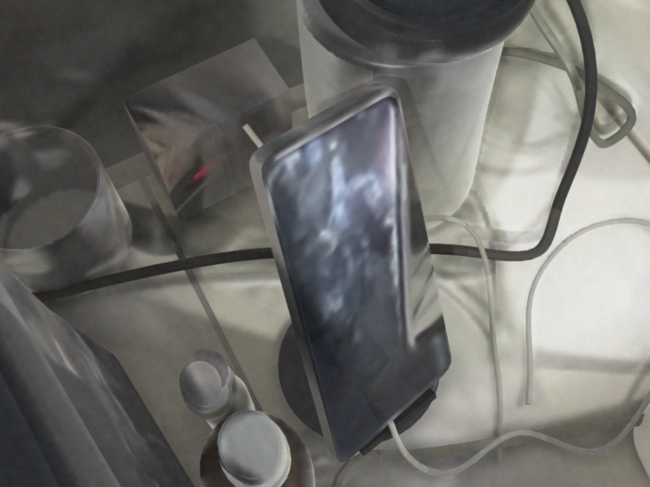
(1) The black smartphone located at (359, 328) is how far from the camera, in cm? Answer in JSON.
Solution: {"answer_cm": 35.9}
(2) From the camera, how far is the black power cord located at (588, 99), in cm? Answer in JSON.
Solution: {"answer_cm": 42.3}
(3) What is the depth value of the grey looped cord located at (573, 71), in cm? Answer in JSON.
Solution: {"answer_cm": 44.1}
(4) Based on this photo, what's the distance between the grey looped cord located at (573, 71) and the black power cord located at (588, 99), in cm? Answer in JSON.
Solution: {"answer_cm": 2.7}
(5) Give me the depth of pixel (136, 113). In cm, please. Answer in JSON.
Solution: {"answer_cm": 42.4}
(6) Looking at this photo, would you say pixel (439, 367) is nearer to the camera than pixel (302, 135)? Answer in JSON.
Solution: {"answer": false}
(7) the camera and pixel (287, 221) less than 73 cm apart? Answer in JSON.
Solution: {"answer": true}
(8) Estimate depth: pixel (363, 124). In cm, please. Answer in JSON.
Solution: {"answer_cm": 31.0}
